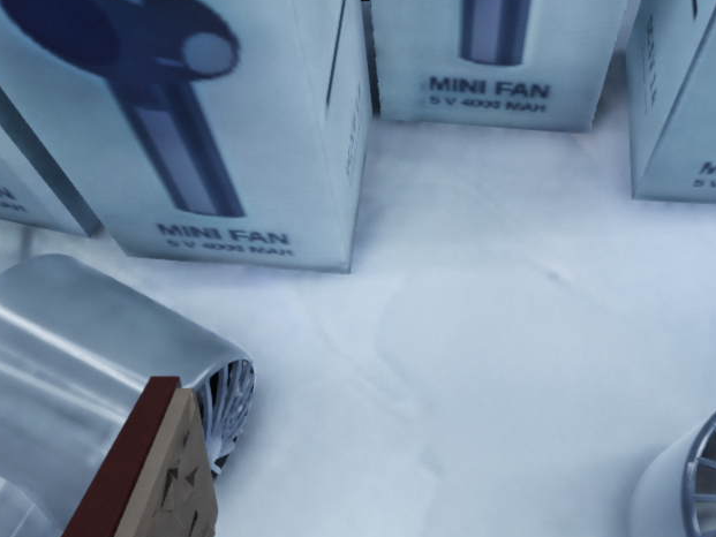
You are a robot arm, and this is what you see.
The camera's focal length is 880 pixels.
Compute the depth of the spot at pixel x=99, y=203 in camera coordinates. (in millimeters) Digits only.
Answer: 247
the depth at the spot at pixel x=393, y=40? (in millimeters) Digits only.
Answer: 256
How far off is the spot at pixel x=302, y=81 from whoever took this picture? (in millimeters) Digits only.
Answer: 182
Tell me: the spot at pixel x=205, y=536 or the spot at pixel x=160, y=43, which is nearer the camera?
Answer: spot at pixel x=205, y=536
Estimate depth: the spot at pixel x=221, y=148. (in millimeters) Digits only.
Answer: 211
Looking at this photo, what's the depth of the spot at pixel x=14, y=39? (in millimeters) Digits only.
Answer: 183
